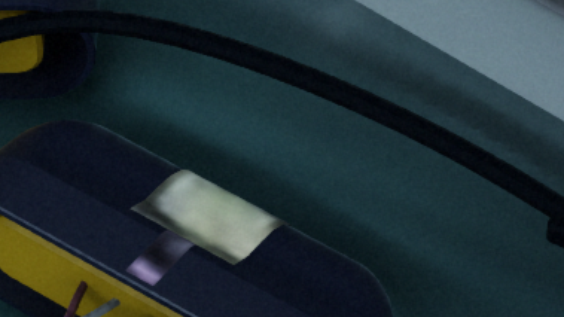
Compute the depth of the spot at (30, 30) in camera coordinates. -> 531 millimetres
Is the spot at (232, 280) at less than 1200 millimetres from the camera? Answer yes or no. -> yes
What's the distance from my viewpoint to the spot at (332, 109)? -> 551 millimetres
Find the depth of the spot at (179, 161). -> 543 millimetres
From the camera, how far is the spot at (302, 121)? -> 549 millimetres
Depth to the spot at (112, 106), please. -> 552 millimetres
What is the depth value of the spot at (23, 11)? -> 537 millimetres
